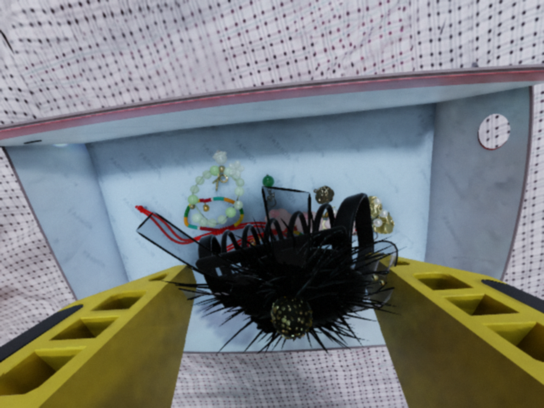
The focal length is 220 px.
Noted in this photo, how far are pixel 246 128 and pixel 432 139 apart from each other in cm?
13.8

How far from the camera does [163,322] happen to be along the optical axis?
0.230 feet

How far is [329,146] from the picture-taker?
0.17 metres

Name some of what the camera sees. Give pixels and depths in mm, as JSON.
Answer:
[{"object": "gold flower pearl earring", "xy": [388, 228], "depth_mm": 168}, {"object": "green beaded bracelet", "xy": [232, 170], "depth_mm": 169}, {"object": "dark bronze earring", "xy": [321, 195], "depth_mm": 169}]

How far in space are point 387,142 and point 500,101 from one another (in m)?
0.06

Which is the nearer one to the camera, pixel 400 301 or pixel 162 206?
pixel 400 301

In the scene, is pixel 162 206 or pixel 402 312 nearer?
pixel 402 312

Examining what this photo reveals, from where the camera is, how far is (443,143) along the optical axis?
0.498ft

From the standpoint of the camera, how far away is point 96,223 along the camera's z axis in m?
0.18

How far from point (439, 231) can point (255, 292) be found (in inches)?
6.53

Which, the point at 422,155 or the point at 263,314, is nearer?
the point at 263,314

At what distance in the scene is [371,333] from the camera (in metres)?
0.16

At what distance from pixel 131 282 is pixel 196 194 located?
113mm

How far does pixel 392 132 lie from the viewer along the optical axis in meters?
0.16

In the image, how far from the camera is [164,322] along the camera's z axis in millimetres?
71

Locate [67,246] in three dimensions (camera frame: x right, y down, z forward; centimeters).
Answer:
(-14.9, 3.1, 15.8)

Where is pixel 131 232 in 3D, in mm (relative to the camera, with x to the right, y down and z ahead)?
(-128, 26, 197)

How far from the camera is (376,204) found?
16.8cm
